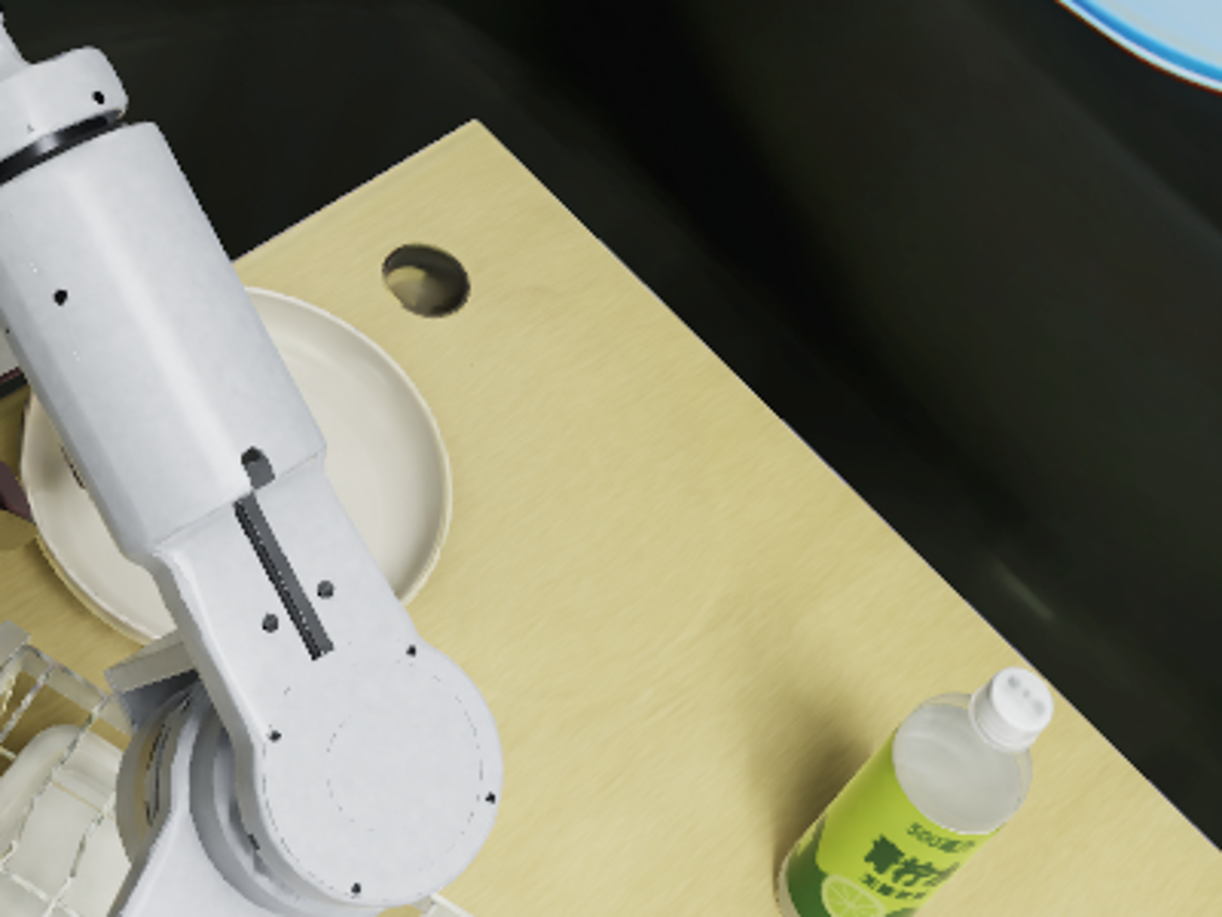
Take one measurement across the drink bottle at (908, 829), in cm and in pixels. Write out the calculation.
True size ≈ 6.1 cm
Edges: (855, 776), (952, 873)
Apparent size = √((952 − 855)² + (873 − 776)²) = 137 px
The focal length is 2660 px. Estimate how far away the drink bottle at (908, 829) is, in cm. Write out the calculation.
Distance = focal length × true size ÷ apparent size = 2660 × 6.1 ÷ 137 = 118.4 cm
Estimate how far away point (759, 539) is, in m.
1.419
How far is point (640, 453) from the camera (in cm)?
142.9
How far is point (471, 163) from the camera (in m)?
1.518
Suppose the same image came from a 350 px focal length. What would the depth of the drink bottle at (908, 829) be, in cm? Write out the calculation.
Distance = focal length × true size ÷ apparent size = 350 × 6.1 ÷ 137 = 15.6 cm
